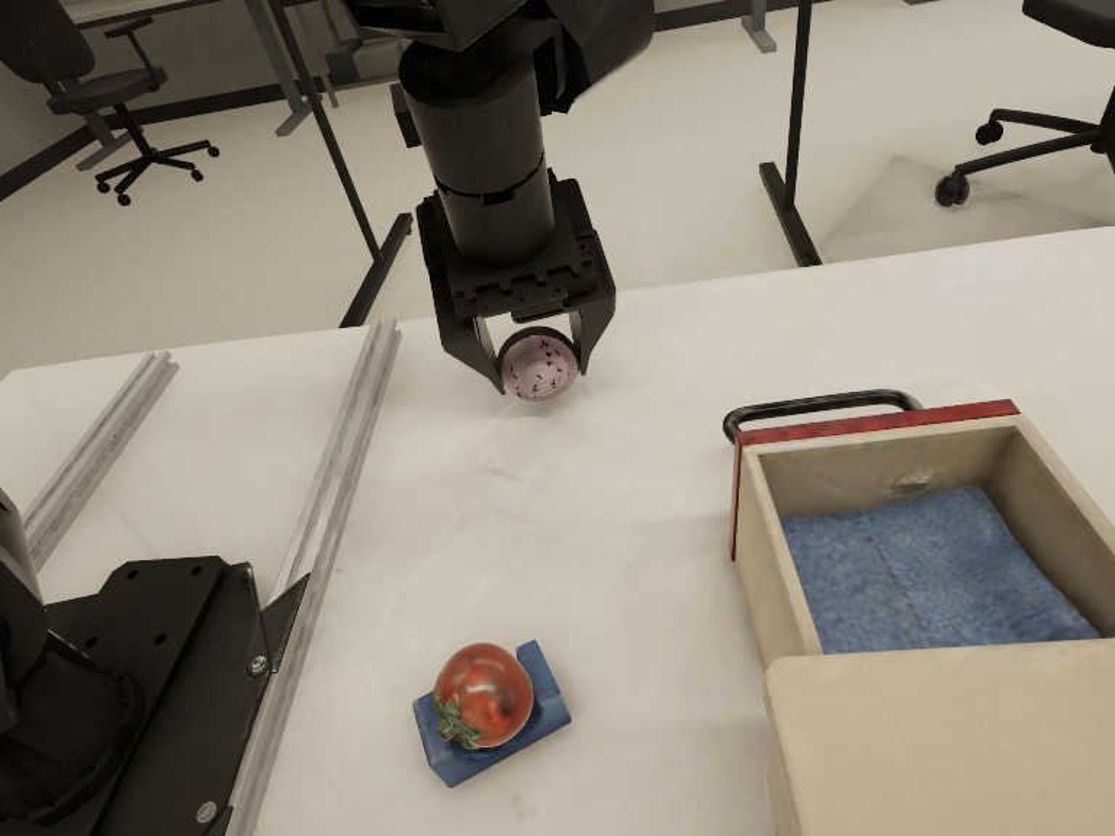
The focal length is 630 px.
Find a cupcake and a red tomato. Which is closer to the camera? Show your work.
Cupcake: pixel (534, 373), depth: about 39.7 cm
Red tomato: pixel (484, 687), depth: about 25.0 cm
Comparison: 25.0 < 39.7
Closer to the camera: red tomato
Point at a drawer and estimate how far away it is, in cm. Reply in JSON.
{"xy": [998, 446], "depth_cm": 26.3}
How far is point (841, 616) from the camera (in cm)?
25.9
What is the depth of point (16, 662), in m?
0.224
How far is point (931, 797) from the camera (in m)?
0.156
